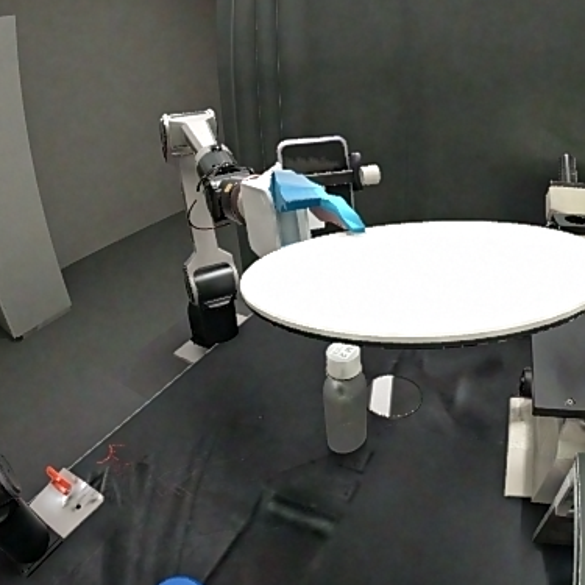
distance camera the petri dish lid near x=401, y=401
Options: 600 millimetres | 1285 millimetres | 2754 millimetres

600 millimetres

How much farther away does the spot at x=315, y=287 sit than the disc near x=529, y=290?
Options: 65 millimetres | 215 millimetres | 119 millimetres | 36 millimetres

36 millimetres

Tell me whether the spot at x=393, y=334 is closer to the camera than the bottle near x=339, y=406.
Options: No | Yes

Yes

